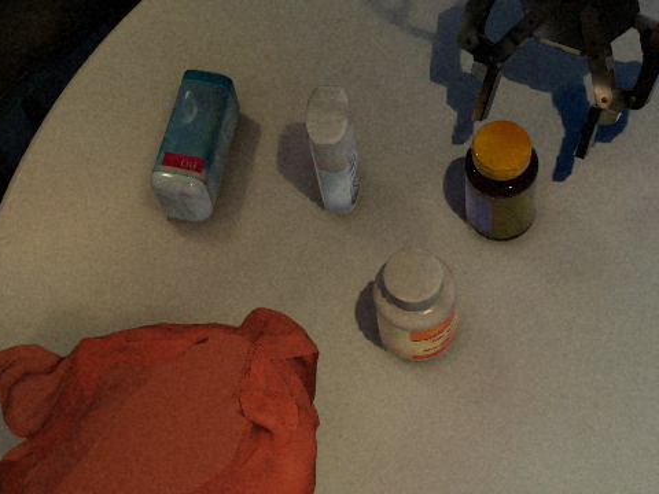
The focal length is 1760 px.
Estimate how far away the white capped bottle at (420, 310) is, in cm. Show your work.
True size ≈ 5.5 cm
Edge pixels: (377, 316), (456, 306)
Size in the image = √((456 − 377)² + (316 − 306)²) = 80 px
Depth = focal length × true size ÷ size in the image = 1760 × 5.5 ÷ 80 = 121.0 cm
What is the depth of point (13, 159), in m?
2.425
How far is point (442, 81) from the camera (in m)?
1.326
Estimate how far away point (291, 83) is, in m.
1.344
